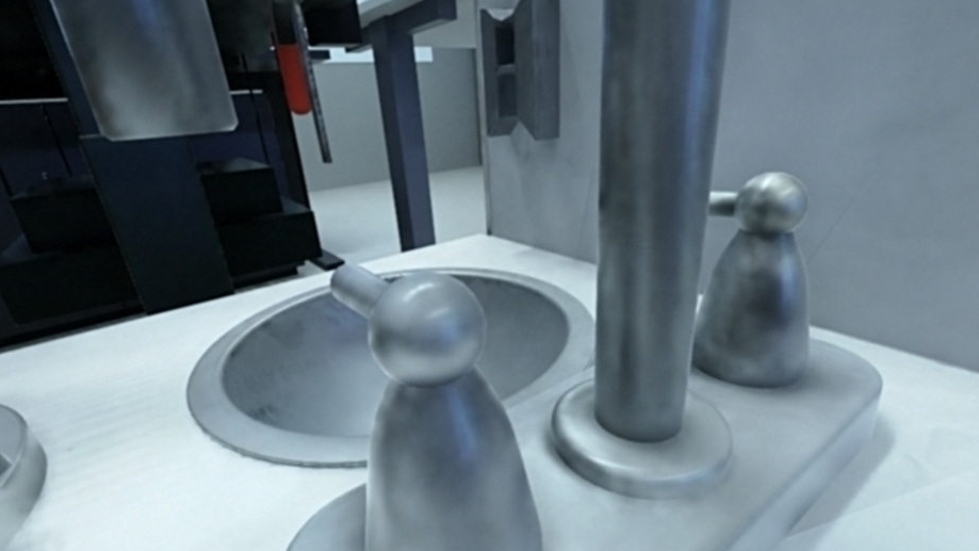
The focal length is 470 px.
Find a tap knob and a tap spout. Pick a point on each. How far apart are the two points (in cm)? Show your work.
Tap knob: at (469, 548), depth ≈ 6.5 cm
Tap spout: at (674, 115), depth ≈ 7.2 cm
Offset in the image plane ≈ 7.0 cm
Depth offset = 7.2 - 6.5 = 0.7 cm
Distance = √(offset in the image plane² + depth offset²) = √(7.0² + 0.7²) = 7.0 cm
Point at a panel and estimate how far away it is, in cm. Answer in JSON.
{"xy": [483, 117], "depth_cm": 31.8}
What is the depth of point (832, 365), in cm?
13.0
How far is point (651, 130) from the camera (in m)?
0.074
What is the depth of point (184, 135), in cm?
43.4
